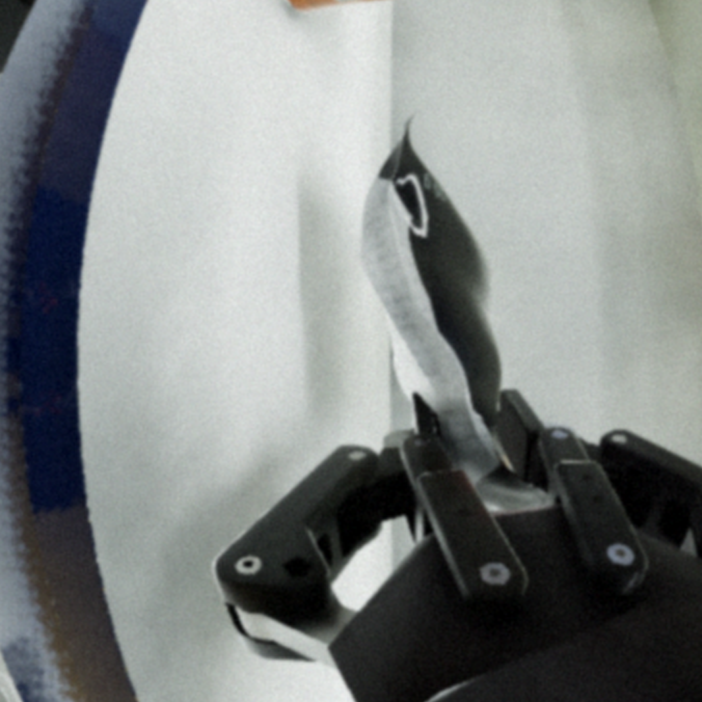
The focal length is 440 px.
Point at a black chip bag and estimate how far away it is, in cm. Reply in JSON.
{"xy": [421, 249], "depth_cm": 14.7}
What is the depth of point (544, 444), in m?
0.123
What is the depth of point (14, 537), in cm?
7.2
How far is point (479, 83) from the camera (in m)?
0.380
